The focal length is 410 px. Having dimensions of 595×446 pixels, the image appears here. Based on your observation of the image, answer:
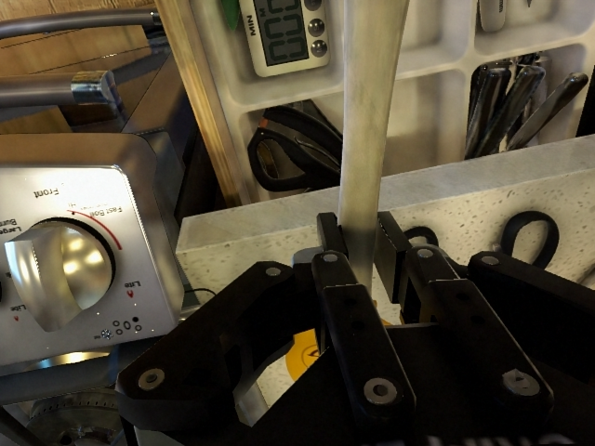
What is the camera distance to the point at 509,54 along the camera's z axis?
30.5cm

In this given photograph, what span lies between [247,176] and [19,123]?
22.5cm

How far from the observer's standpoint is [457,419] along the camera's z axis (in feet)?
0.247

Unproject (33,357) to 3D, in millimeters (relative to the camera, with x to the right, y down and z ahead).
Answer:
(-163, 83, 251)

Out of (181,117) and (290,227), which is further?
(181,117)

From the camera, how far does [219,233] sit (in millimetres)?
260

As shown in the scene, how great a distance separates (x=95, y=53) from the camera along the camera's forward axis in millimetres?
584

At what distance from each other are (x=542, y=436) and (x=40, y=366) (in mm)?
394

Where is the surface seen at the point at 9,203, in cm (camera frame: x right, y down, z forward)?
(-15.7, -1.1, 22.2)

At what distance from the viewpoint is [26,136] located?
0.803ft

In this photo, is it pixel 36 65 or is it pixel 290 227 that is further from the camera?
pixel 36 65

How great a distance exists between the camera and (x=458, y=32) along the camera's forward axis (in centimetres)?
30.6

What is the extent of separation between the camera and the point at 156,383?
0.082m

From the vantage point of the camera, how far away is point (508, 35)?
323 millimetres

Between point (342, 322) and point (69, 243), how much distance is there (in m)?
0.179

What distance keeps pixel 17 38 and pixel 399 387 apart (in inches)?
44.67

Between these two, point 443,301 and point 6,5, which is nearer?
point 443,301
